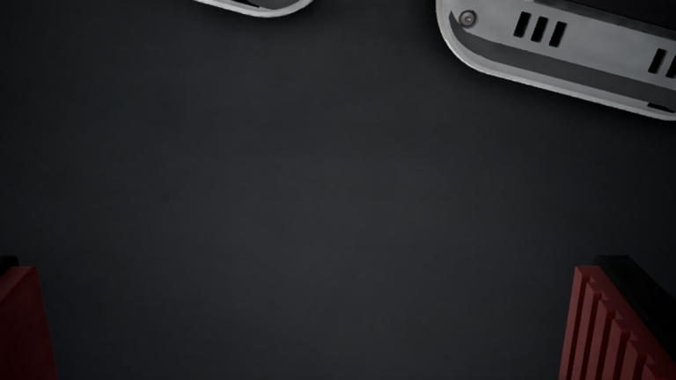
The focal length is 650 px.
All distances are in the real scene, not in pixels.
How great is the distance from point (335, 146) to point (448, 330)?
0.056 meters

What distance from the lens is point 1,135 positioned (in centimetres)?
14.7

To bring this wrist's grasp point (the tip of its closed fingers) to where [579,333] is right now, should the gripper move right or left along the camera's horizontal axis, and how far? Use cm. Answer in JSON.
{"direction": "right", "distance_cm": 3.5}

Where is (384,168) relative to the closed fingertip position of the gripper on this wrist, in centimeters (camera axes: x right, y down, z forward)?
(1.5, -2.2, 5.2)

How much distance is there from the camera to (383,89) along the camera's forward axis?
0.459 ft

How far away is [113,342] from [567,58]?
0.128m

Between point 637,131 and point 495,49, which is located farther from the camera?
point 637,131

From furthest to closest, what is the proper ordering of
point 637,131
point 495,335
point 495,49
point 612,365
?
point 495,335, point 637,131, point 495,49, point 612,365

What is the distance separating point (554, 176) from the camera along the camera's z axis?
0.146 metres

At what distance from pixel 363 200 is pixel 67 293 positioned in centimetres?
7.8

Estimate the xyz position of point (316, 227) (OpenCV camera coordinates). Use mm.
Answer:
(-5, 9, 153)

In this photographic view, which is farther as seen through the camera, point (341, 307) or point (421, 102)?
point (341, 307)

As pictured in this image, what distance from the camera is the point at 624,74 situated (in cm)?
12.2

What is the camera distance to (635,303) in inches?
2.94

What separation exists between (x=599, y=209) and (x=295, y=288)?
0.242 ft

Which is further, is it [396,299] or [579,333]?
[396,299]

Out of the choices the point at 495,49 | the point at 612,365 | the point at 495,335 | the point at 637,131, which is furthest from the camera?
the point at 495,335

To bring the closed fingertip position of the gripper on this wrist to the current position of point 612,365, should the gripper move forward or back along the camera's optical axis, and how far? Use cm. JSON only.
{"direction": "back", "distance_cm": 2.2}

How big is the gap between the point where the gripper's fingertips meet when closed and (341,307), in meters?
0.067

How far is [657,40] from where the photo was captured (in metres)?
0.119

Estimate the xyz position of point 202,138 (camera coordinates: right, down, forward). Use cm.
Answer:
(-3.0, -1.2, 14.6)

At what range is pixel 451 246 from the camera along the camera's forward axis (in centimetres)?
15.4

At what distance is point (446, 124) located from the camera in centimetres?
14.2

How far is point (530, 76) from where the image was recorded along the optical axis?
124mm

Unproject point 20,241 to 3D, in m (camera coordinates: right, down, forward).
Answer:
(-0.077, 0.012, 0.157)

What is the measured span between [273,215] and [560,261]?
0.225ft

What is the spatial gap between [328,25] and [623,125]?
6.7cm
